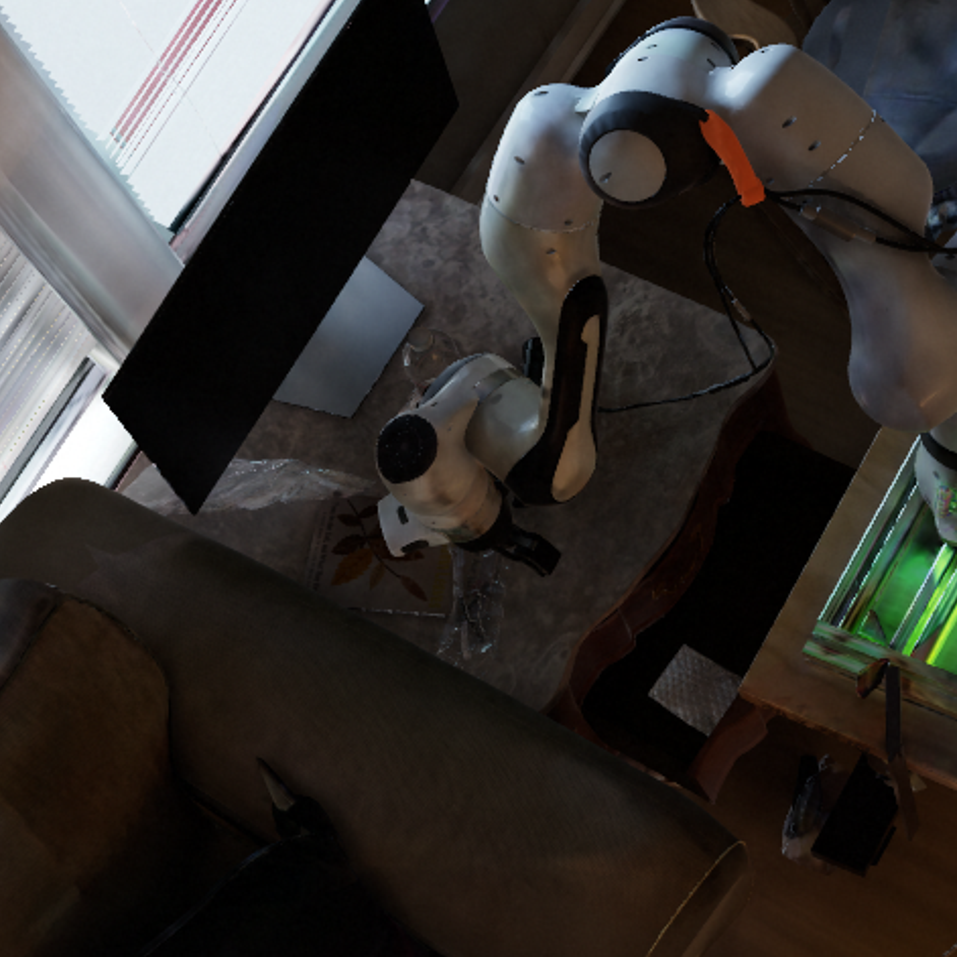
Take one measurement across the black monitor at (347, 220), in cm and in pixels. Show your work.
Real span ≈ 60.6 cm
Endpoints: (172, 489), (447, 69)
Span in the image = √((447 - 172)² + (489 - 69)²) = 502 px
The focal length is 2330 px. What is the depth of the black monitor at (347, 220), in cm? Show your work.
Depth = focal length · real span / span in the image = 2330 · 60.6 / 502 = 281.3 cm
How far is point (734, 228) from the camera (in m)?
3.382
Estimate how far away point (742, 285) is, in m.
3.348
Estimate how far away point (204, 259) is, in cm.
252.5
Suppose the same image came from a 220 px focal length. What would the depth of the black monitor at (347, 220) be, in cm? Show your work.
Depth = focal length · real span / span in the image = 220 · 60.6 / 502 = 26.6 cm
